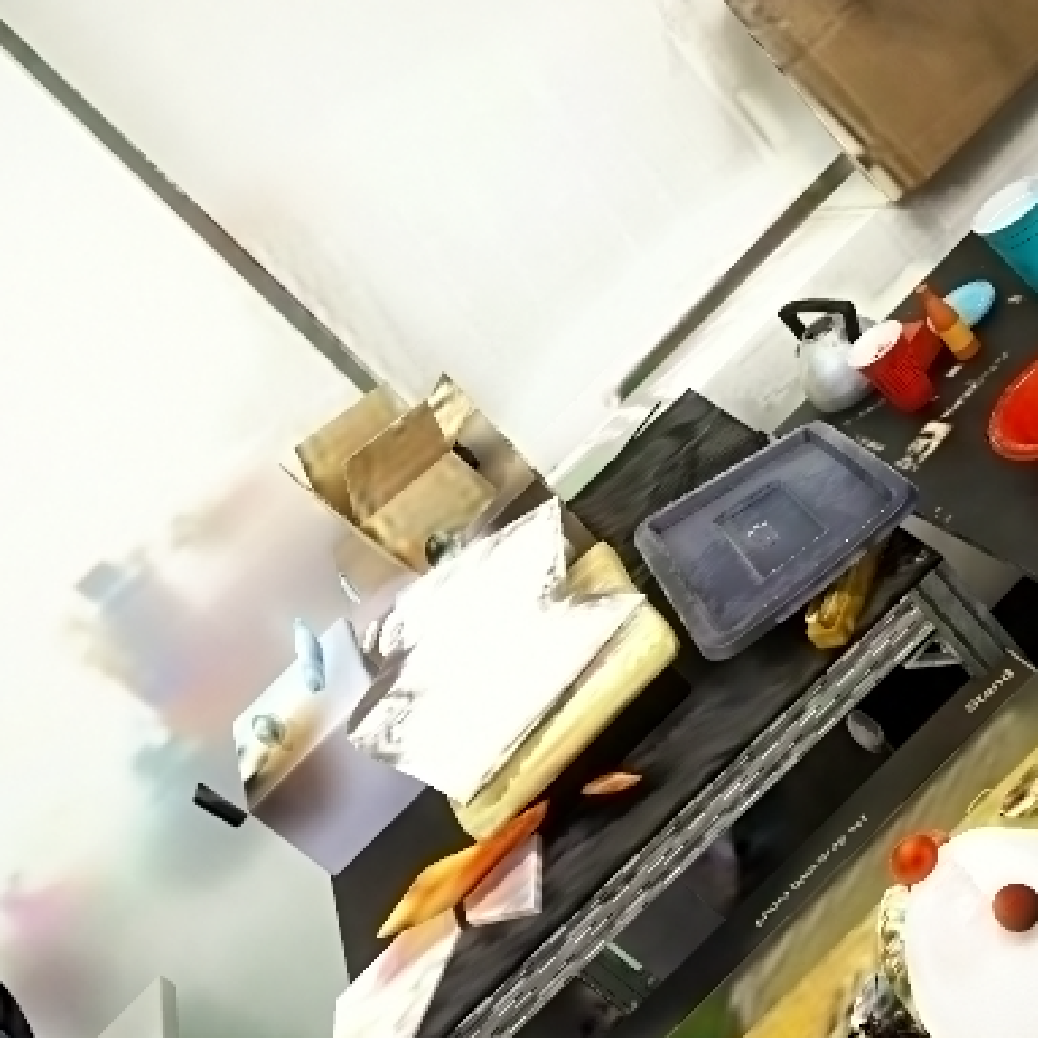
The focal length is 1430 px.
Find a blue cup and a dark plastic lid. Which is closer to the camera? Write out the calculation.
Blue cup: pixel (1001, 220), depth ~ 173.9 cm
Dark plastic lid: pixel (760, 562), depth ~ 149.3 cm
Depths: 149.3 < 173.9
Closer to the camera: dark plastic lid
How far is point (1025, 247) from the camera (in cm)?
167.9
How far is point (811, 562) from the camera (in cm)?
142.0
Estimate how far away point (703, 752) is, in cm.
140.0
